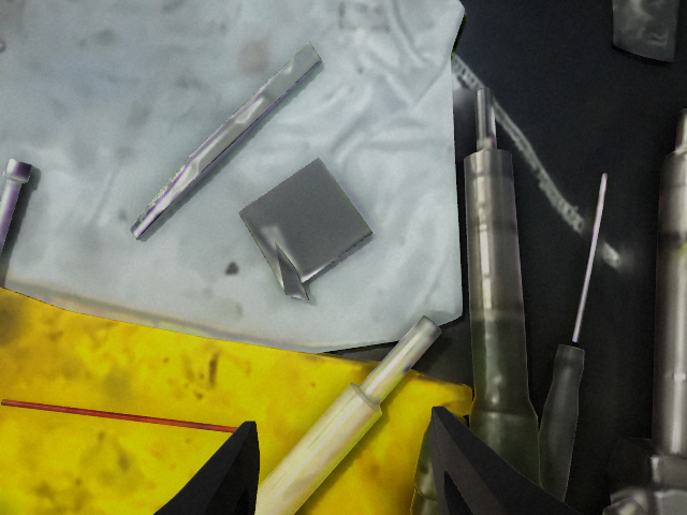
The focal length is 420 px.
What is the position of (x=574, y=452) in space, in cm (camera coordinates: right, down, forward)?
(9.9, 8.3, 18.2)

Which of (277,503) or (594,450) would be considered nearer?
(277,503)

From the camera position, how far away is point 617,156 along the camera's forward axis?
0.18 meters

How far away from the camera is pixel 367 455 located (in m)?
0.18

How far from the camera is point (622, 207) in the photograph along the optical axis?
18.3 cm

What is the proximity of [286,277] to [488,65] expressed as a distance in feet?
0.41

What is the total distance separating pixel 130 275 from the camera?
0.18m

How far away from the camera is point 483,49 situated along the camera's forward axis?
0.18 meters

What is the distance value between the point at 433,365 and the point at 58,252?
164mm

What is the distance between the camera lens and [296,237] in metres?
0.17

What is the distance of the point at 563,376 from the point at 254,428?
13.1 centimetres

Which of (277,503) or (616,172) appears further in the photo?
(616,172)

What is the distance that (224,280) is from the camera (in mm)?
177

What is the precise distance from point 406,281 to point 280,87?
0.313 ft

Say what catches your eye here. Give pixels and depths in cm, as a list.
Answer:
- stepped metal rod (501, 392): 16.2 cm
- thin metal strip (262, 97): 17.4 cm
- slim metal rod (14, 182): 17.1 cm
- grey sandpaper square (294, 212): 17.4 cm
- cream rod (308, 464): 16.2 cm
- red straw (37, 406): 17.2 cm

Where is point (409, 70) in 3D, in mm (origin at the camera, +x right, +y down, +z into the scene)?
(28, -79, 178)

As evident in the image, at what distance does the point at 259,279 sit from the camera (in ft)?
0.58
